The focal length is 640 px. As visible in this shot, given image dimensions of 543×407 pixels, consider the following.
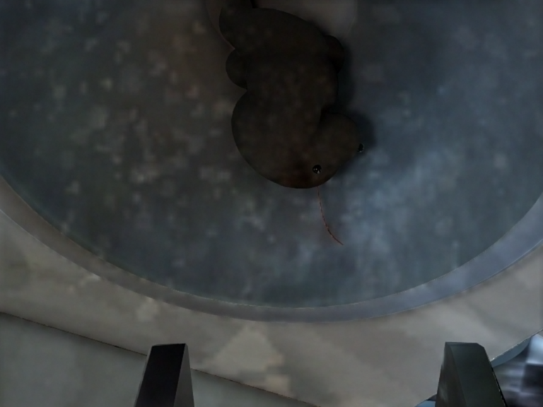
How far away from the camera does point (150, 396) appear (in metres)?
0.096

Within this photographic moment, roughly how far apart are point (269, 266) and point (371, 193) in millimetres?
42

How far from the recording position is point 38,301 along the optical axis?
22.5 cm

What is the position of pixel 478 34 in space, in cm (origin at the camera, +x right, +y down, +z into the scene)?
(5.6, -4.6, 17.2)

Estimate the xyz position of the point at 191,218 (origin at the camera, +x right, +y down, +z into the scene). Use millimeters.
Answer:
(-27, 5, 219)

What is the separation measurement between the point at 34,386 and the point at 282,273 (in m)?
0.096

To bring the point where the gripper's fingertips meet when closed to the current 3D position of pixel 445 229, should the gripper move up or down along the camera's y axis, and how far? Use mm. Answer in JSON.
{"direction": "up", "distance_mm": 22}

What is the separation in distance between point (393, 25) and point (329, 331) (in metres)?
0.102

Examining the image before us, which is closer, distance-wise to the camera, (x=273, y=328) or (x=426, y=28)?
(x=426, y=28)

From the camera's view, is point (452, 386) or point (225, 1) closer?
point (452, 386)

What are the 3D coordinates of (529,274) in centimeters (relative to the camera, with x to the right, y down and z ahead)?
(7.4, 2.0, 18.3)

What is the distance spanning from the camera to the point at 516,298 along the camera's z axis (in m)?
0.192

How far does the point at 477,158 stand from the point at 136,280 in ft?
0.364

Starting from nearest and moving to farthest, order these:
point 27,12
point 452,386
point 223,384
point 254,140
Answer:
1. point 452,386
2. point 27,12
3. point 254,140
4. point 223,384

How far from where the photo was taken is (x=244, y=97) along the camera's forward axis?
194 mm

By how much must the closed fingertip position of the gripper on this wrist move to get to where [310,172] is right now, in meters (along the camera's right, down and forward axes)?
(0.004, -0.039, 0.076)

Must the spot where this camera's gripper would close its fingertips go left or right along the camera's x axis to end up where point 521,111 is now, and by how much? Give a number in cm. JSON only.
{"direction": "right", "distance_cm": 5.7}

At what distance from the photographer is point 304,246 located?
8.59 inches

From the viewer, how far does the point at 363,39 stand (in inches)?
7.95

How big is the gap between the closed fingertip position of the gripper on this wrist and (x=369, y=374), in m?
0.133

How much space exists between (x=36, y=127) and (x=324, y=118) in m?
0.083

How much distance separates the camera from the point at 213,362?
0.807 feet

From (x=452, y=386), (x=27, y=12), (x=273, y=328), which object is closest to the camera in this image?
(x=452, y=386)

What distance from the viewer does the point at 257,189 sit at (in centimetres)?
22.5

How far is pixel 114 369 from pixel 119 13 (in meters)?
0.129

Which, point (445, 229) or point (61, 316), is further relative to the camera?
point (61, 316)

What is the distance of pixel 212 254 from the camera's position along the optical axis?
0.712ft
